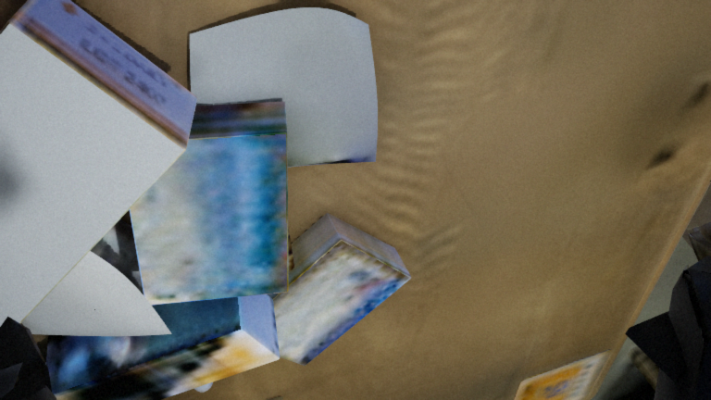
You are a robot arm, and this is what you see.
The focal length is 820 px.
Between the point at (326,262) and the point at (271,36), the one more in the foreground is the point at (271,36).
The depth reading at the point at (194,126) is 372 mm.
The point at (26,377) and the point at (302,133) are 289 mm apart.
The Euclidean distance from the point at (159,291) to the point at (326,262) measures 109 mm.
